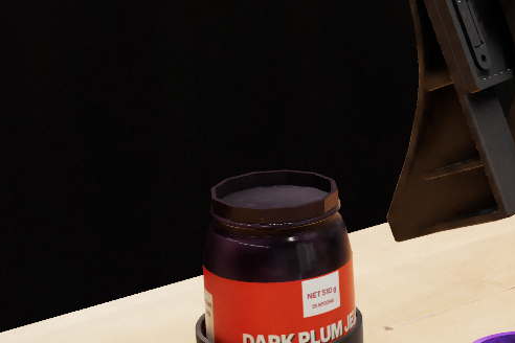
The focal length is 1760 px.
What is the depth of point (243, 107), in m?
1.42
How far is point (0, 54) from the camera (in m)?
1.29
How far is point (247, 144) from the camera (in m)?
1.43
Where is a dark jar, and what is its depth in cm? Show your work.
Position in the image: (297, 272)
Edges: (203, 265), (352, 257)
Apparent size = sqrt((352 - 203)**2 + (265 - 257)**2) = 149 px
True size ~ 7.0 cm
Depth = focal length * true size / apparent size = 1760 * 7.0 / 149 = 82.7 cm
